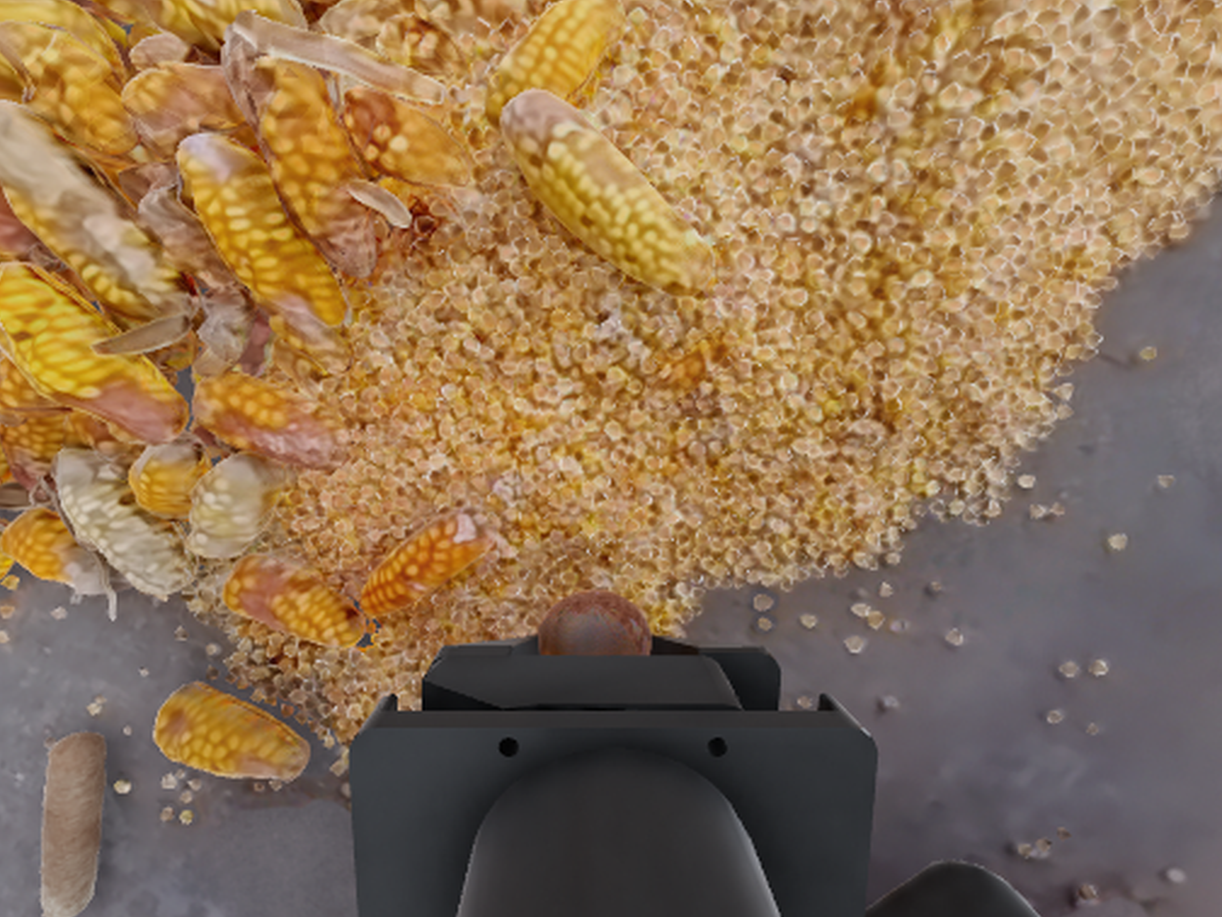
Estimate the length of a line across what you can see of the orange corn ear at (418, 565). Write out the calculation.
Physical span ≈ 7.9 cm
Edges: (362, 608), (484, 516)
Apparent span = sqrt((484 - 362)^2 + (608 - 516)^2) = 153 px
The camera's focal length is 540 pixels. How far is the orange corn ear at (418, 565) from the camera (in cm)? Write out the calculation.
Distance = focal length * physical span / apparent span = 540 * 7.9 / 153 = 27.9 cm
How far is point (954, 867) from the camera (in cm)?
24.1
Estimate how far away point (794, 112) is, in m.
0.236
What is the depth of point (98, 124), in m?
0.200
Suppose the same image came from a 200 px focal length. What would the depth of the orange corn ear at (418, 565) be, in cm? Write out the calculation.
Distance = focal length * physical span / apparent span = 200 * 7.9 / 153 = 10.3 cm
